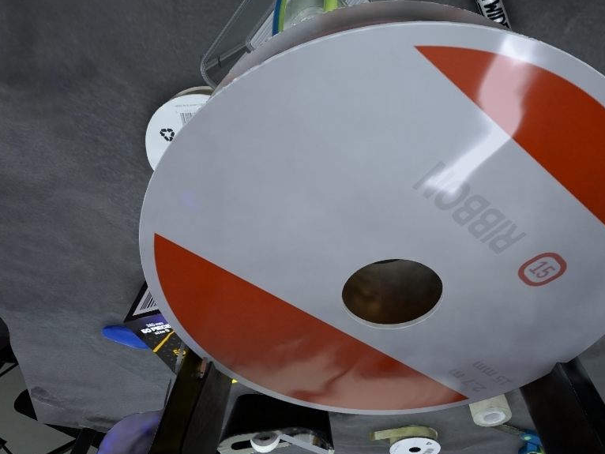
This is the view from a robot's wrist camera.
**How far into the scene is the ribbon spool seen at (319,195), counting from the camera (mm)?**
61

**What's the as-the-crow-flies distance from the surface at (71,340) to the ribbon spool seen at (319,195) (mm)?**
550

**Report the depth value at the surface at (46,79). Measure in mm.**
303

